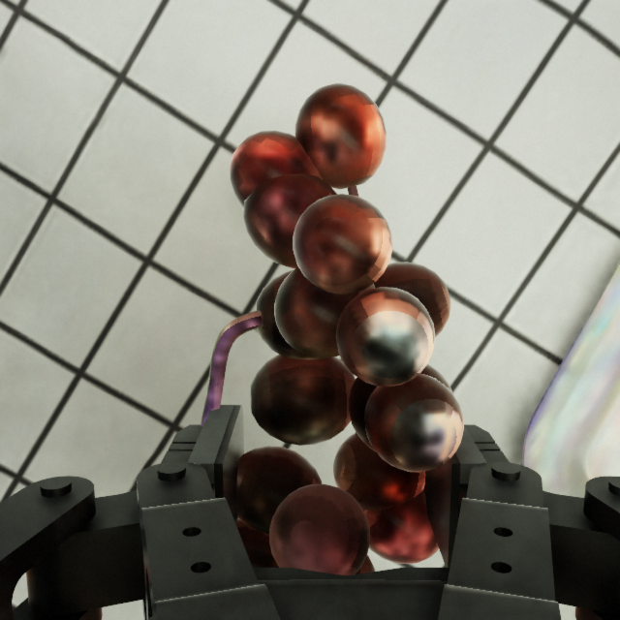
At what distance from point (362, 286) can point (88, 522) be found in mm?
61

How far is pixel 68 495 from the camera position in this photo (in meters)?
0.117

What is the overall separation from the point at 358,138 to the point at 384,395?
51mm

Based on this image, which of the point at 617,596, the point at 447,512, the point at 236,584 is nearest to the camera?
the point at 236,584

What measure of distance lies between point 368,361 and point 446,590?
0.052 m

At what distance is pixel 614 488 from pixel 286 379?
66mm

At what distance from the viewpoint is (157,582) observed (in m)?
0.084

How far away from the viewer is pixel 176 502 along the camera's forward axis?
115mm

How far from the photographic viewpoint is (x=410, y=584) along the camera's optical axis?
0.309ft

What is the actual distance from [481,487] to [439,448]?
11 mm

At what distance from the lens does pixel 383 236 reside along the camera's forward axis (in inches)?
4.95

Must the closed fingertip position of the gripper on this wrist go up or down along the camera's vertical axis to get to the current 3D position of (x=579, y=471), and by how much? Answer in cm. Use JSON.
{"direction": "down", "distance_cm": 2.5}

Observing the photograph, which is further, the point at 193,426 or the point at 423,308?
the point at 193,426

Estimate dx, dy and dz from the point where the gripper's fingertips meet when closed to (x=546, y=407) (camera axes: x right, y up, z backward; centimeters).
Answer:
(7.6, 0.0, -7.9)

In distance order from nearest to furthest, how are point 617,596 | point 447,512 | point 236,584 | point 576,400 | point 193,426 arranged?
point 236,584 < point 617,596 < point 447,512 < point 193,426 < point 576,400

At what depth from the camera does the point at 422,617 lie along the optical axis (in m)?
0.087

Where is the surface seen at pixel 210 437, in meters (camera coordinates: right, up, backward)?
(-0.020, -0.026, -0.145)

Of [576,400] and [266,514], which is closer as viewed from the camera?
[266,514]

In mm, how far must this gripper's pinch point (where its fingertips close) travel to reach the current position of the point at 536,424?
108

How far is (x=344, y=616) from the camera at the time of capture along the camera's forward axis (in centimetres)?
8.7

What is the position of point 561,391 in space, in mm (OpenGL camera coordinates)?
(86, -28, -244)

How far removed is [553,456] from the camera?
0.251 metres

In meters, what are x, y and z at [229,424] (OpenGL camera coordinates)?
(-0.017, -0.024, -0.152)

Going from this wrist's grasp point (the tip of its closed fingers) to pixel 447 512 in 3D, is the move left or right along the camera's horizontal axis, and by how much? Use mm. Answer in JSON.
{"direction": "right", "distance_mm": 21}

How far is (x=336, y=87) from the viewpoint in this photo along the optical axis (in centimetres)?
14.5

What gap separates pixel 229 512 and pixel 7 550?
0.031m

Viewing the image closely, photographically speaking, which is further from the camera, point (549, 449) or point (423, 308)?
point (549, 449)
